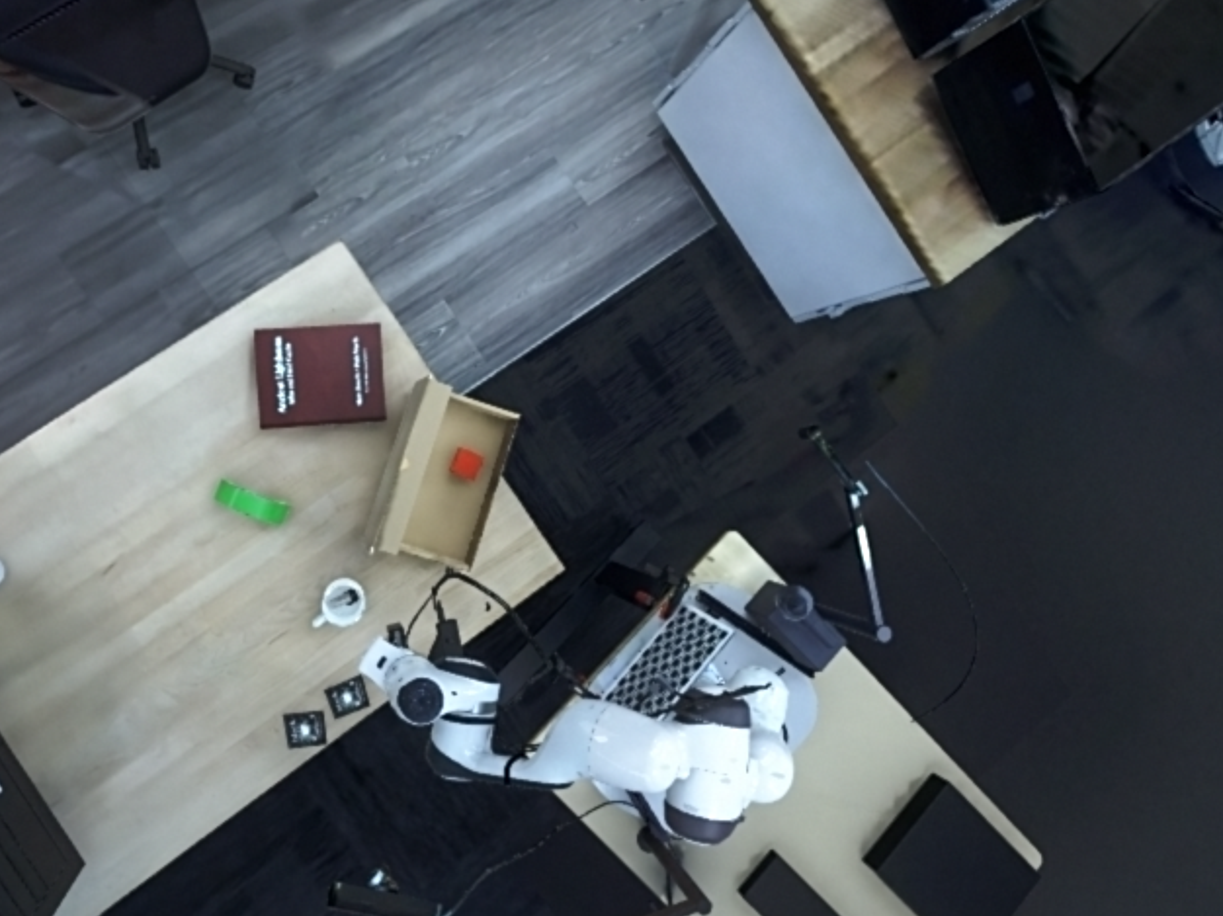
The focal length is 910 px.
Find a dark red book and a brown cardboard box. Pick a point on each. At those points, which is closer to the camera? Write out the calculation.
Dark red book: at (311, 358), depth ≈ 176.9 cm
Brown cardboard box: at (407, 500), depth ≈ 154.1 cm
Depths: 154.1 < 176.9
Closer: brown cardboard box
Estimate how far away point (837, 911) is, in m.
2.036
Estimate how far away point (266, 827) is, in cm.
255.9
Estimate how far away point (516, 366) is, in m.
2.776
